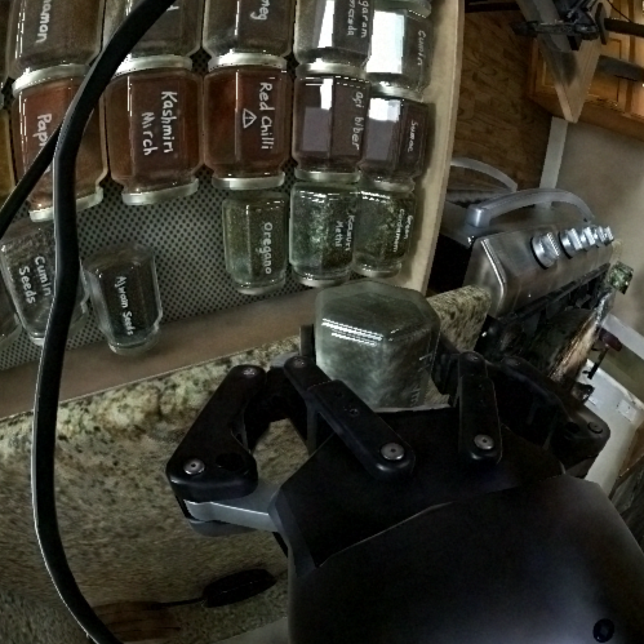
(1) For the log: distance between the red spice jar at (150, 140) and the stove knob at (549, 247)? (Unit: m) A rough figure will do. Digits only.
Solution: 0.47
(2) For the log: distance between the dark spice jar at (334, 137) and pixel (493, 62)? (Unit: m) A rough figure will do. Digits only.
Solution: 1.82
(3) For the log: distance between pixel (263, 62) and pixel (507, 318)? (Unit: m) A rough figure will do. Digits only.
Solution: 0.38
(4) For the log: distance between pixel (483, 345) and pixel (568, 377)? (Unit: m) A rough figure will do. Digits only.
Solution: 0.16
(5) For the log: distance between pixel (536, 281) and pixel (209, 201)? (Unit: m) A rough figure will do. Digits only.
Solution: 0.42
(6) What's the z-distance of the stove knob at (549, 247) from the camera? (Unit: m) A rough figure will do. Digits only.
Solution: 0.37
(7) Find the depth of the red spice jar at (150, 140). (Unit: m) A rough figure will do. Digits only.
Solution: 0.17
